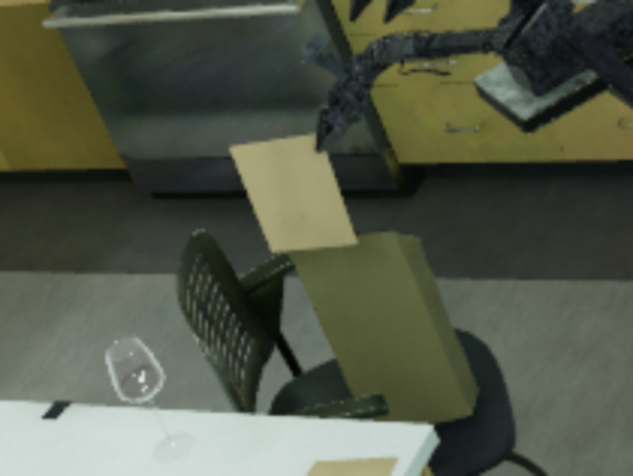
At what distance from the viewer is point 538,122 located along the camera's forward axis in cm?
446.2

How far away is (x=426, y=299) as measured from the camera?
176.39 inches

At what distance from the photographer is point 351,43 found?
610.7 centimetres

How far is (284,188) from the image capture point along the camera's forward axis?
4.33m

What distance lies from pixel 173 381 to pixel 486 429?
1.66 metres

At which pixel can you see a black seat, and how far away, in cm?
[263,293], 475.8 cm

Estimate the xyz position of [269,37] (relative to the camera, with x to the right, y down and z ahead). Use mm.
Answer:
(-115, -494, 6150)

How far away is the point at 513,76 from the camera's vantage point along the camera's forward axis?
4.54 m

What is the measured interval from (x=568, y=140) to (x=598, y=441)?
93.6 centimetres

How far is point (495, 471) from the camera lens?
5.38 metres

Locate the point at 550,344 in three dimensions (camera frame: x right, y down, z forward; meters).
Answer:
(0.526, 0.241, 5.666)

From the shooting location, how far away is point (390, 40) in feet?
13.63

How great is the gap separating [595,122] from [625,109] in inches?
3.70

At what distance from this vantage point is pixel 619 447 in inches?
208.51
